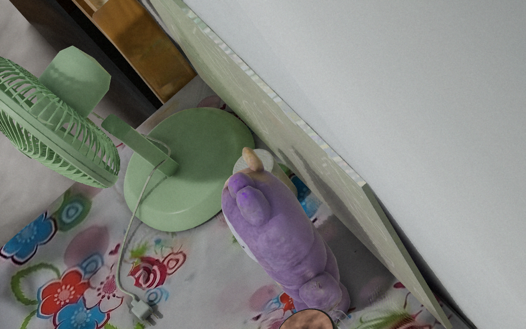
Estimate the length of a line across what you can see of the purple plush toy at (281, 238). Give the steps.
Actual size ≈ 8.1 cm
Edge pixels: (252, 258), (310, 220)
Size in pixels = √((310 − 252)² + (258 − 220)²) = 69 px
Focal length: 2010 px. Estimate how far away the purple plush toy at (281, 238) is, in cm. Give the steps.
Distance from the camera = focal length × actual size / size in pixels = 2010 × 8.1 / 69 = 236.0 cm
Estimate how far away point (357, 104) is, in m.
1.482
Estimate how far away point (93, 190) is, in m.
2.675
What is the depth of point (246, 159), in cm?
230.9
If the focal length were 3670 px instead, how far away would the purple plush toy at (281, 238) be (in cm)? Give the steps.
Distance from the camera = focal length × actual size / size in pixels = 3670 × 8.1 / 69 = 430.8 cm
